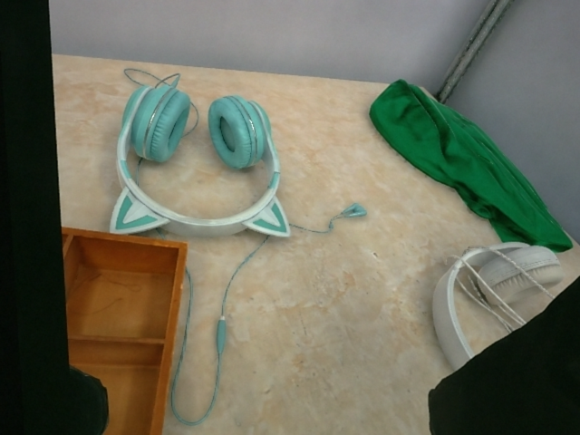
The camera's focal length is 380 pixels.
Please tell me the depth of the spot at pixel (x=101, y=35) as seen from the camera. Roughly 53.7 cm from the viewpoint.
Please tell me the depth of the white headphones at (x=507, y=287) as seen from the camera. Roughly 41.1 cm from the viewpoint.
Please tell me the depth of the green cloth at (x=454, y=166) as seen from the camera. Roughly 59.2 cm from the viewpoint.
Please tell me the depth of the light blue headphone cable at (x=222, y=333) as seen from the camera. Roughly 32.9 cm from the viewpoint.
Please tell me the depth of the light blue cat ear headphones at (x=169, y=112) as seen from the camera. Roughly 40.0 cm from the viewpoint.
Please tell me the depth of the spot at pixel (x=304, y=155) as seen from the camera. Roughly 54.5 cm from the viewpoint.
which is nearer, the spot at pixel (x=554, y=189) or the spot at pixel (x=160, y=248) The spot at pixel (x=160, y=248), it seems.
